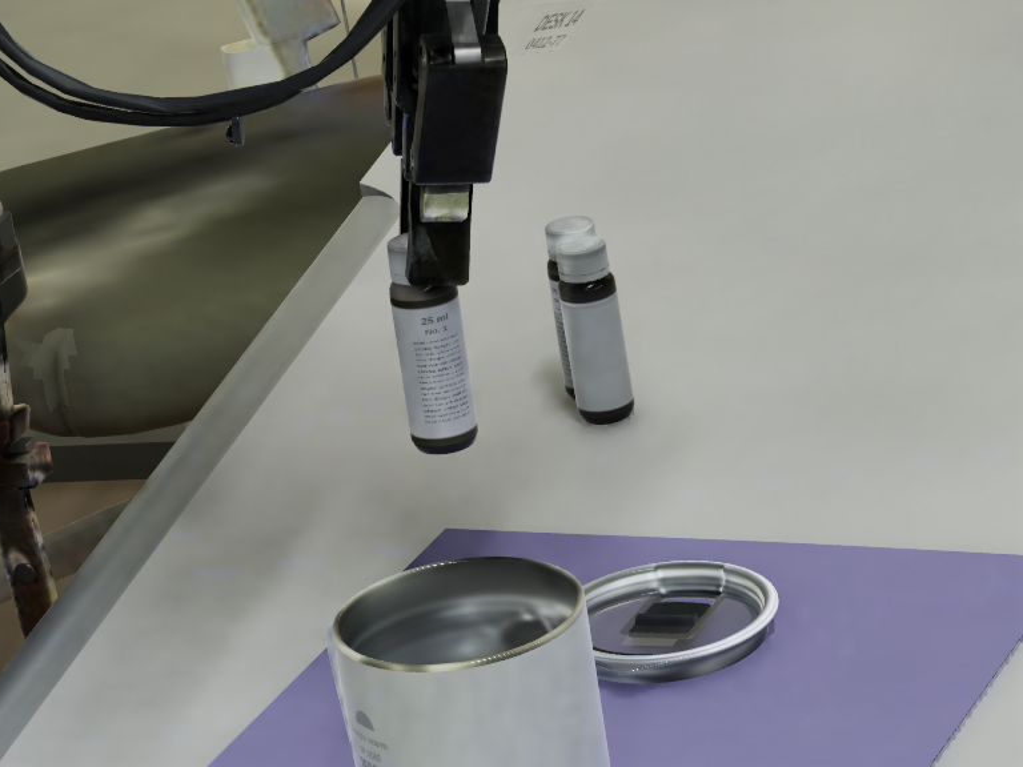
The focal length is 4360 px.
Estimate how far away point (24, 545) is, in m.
1.867
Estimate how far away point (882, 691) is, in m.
1.553
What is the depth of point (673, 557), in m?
1.689
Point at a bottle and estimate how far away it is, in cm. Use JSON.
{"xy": [426, 318], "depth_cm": 153.0}
